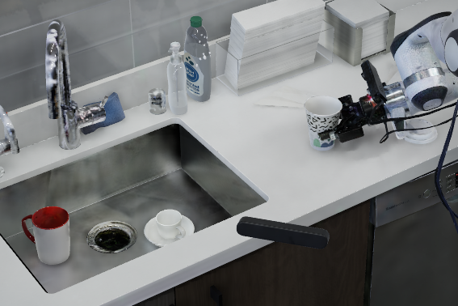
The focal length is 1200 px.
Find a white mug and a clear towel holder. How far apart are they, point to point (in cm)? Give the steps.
White mug: at (46, 226), depth: about 285.1 cm
Clear towel holder: at (253, 76), depth: about 308.4 cm
Gap in the image plane: about 61.6 cm
Depth gap = 308.4 - 285.1 = 23.3 cm
Straight-line distance = sqrt(gap in the image plane^2 + depth gap^2) = sqrt(61.6^2 + 23.3^2) = 65.9 cm
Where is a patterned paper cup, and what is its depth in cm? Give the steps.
Position in the image: (322, 108)
Edges: (323, 94), (323, 150)
Apparent size = 150 - 94 = 56 px
Actual size: about 13.3 cm
Depth = focal length * actual size / apparent size = 1200 * 13.3 / 56 = 285.0 cm
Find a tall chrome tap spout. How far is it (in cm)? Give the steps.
Position in the image: (63, 99)
Edges: (53, 19), (60, 117)
Apparent size = sqrt((60 - 53)^2 + (117 - 19)^2) = 98 px
Actual size: about 21.7 cm
Depth = focal length * actual size / apparent size = 1200 * 21.7 / 98 = 265.7 cm
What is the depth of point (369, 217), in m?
2.887
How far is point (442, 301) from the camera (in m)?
3.208
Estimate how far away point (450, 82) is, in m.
2.781
